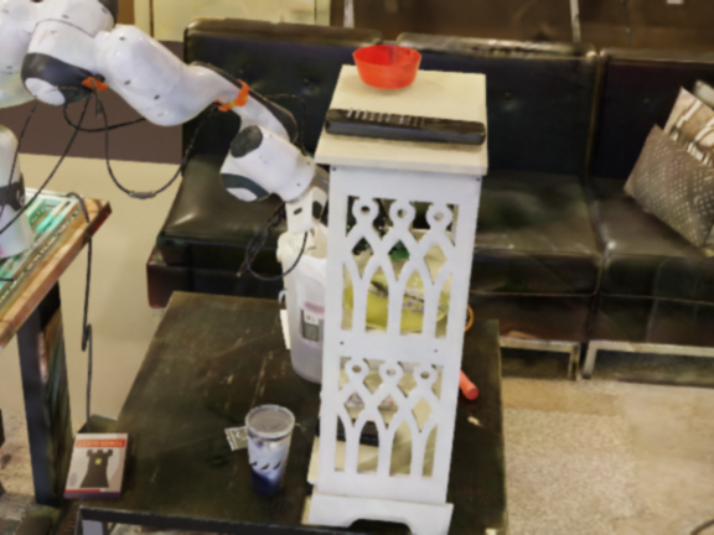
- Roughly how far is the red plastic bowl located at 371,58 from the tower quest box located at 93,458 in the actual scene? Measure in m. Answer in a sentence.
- The direct distance between the red plastic bowl located at 371,58 and the tower quest box located at 93,458 works out to 0.9 m.
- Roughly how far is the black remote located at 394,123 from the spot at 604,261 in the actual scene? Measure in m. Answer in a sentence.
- The direct distance between the black remote located at 394,123 and the spot at 604,261 works out to 1.4 m.
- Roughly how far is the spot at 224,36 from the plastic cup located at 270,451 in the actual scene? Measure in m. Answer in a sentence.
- The direct distance between the spot at 224,36 and the plastic cup located at 270,451 works out to 1.7 m.
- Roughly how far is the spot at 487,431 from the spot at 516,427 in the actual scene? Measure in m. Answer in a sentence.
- The direct distance between the spot at 487,431 and the spot at 516,427 works out to 0.7 m.
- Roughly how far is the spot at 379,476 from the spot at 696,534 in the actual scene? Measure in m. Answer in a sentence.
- The direct distance between the spot at 379,476 and the spot at 696,534 works out to 1.0 m.
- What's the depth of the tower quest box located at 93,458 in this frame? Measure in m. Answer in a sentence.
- The distance from the camera to the tower quest box located at 93,458 is 2.2 m.
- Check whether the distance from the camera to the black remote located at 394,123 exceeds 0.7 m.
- Yes
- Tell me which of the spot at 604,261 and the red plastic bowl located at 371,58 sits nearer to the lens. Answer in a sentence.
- Of the spot at 604,261 and the red plastic bowl located at 371,58, the one in front from the camera's view is the red plastic bowl located at 371,58.
